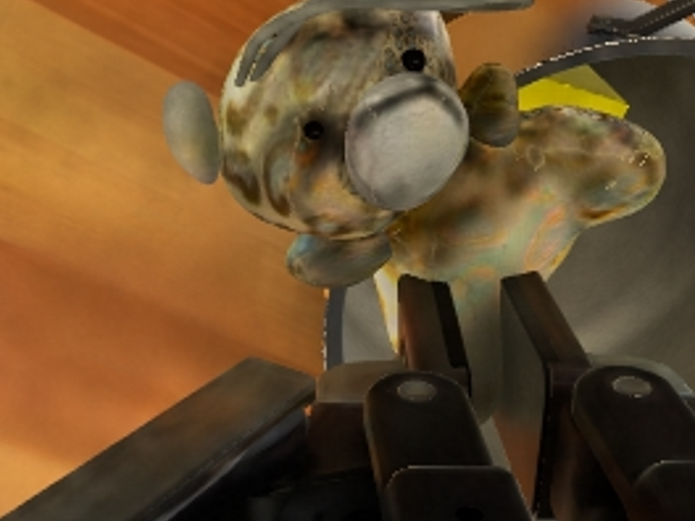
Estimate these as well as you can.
| the toy seen at (356,138) z distance from camera | 136 mm |
| distant one of pixel (298,309), pixel (314,261) | pixel (298,309) |
| pixel (130,459) range from camera | 103 mm |
| Euclidean the toy seen at (356,138)–pixel (61,96) | 145 mm |
